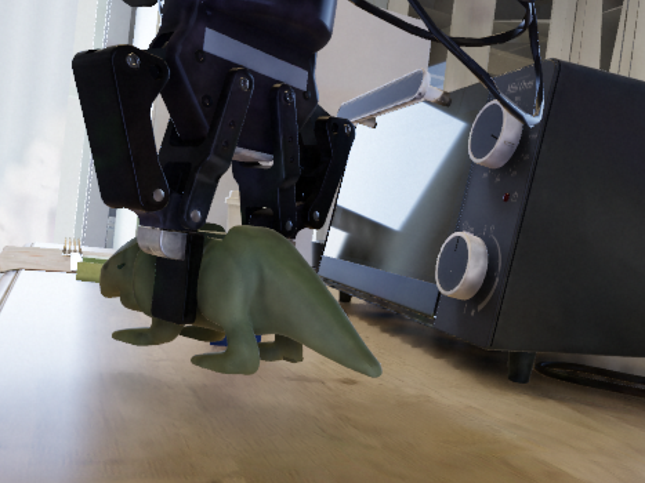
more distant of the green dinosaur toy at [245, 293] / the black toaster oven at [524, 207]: black toaster oven
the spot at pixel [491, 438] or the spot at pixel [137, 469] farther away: spot at pixel [491, 438]
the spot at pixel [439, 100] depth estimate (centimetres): 49.2
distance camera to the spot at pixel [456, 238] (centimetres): 40.0
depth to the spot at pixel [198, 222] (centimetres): 24.8
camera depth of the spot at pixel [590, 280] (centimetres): 39.1
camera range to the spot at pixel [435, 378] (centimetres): 37.7
